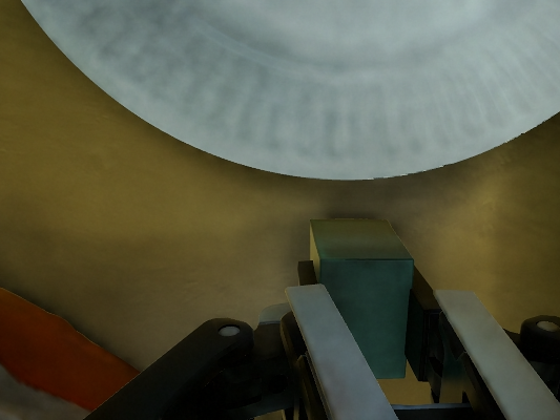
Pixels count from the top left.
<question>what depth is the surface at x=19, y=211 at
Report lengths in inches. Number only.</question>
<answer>7.2</answer>
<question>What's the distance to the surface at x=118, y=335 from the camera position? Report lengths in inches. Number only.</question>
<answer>7.8</answer>
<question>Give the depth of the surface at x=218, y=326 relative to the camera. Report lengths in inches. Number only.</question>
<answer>4.7</answer>
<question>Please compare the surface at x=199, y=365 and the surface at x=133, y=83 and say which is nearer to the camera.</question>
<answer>surface at x=199, y=365</answer>
